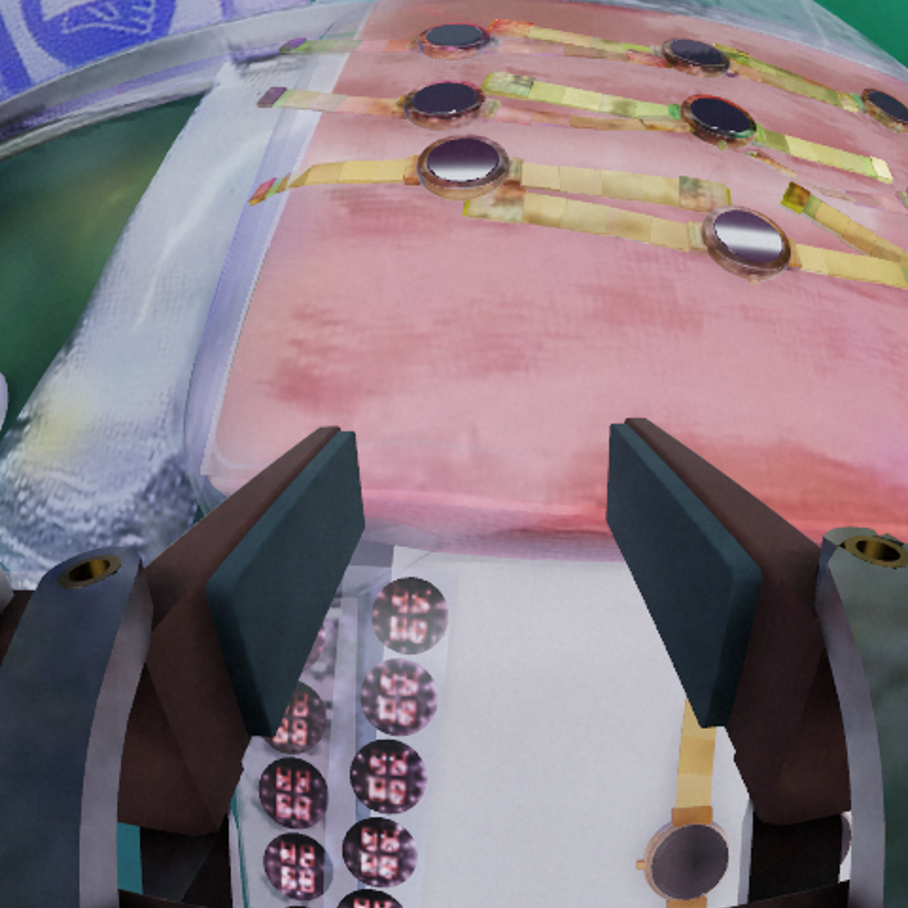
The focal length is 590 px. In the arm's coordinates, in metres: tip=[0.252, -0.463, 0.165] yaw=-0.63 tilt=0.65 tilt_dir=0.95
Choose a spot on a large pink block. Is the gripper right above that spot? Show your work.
Large pink block: at (570, 526)
Spot straight below the gripper: (491, 583)
Error right in the image ≈ 0.028 m
Error up in the image ≈ 0.011 m
Image right, in the arm's axes = (cos(yaw), sin(yaw)) = (cos(-0.63), sin(-0.63)) = (0.808, -0.589)
Image up, in the arm's axes = (-sin(yaw), cos(yaw)) = (0.589, 0.808)
Move = error right · image right + error up · image up = 0.028 · (0.808, -0.589) + 0.011 · (0.589, 0.808) = (0.029, -0.008) m
Target = tip + move = (0.252, -0.463) + (0.029, -0.008) = (0.281, -0.471) m
Distance to move = √(0.029² + (-0.008)²) = 0.030 m
Lined up (within 0.02 m)? 0.030 ≥ 0.02, so no
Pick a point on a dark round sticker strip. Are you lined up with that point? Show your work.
Dark round sticker strip: at (369, 848)
Spot straight below the gripper: (491, 583)
Error right in the image ≈ -0.054 m
Error up in the image ≈ -0.113 m
Image right, in the arm's axes = (cos(yaw), sin(yaw)) = (cos(-0.63), sin(-0.63)) = (0.808, -0.589)
Image up, in the arm's axes = (-sin(yaw), cos(yaw)) = (0.589, 0.808)
Move = error right · image right + error up · image up = -0.054 · (0.808, -0.589) + (-0.113) · (0.589, 0.808) = (-0.110, -0.059) m
Target = tip + move = (0.252, -0.463) + (-0.110, -0.059) = (0.142, -0.522) m
Distance to move = √((-0.110)² + (-0.059)²) = 0.125 m
Lined up (within 0.02 m)? 0.125 ≥ 0.02, so no
